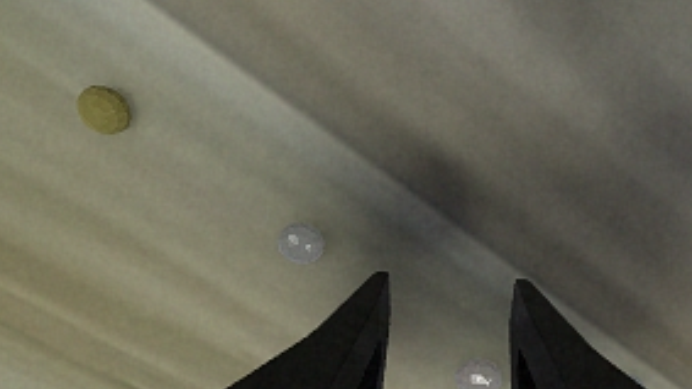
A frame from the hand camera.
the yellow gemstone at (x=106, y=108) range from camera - 13 cm
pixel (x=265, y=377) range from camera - 7 cm
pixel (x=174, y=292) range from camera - 16 cm
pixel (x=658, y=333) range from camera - 14 cm
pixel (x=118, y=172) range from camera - 14 cm
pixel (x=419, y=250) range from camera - 14 cm
